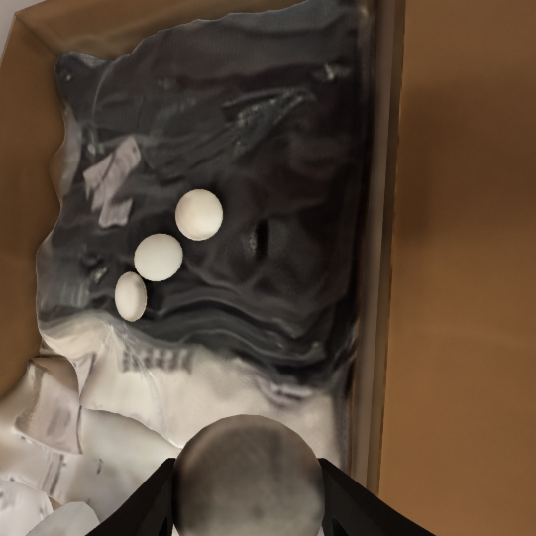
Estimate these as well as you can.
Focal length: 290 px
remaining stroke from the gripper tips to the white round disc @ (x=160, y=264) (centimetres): 16
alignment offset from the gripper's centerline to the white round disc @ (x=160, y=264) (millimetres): left: 63; up: 54
